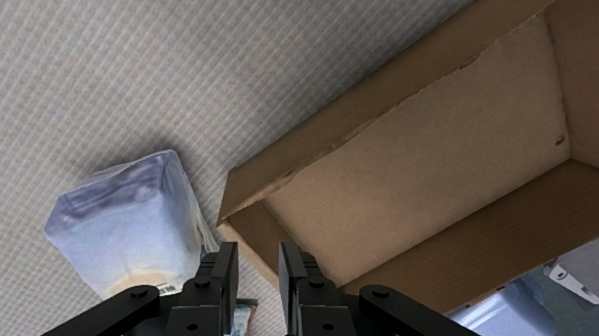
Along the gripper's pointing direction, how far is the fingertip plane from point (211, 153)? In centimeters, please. about 23.1 cm
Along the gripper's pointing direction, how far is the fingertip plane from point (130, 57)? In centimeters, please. about 19.3 cm
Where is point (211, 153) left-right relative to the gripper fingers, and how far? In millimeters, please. left: 49 mm
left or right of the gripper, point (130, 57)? left
